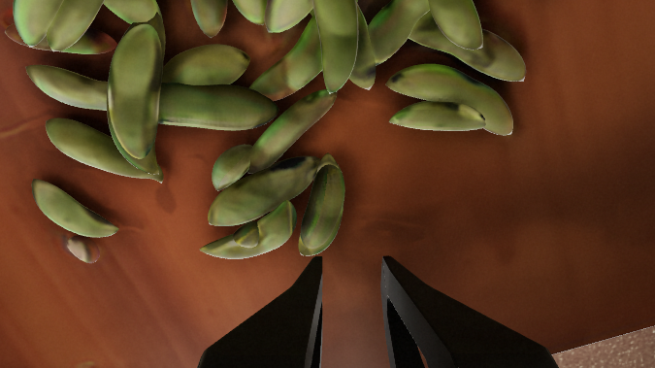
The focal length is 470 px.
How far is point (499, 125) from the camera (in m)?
0.14
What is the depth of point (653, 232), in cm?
16.5
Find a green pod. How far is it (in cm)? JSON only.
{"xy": [146, 42], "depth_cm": 12.9}
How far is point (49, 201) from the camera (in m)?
0.15
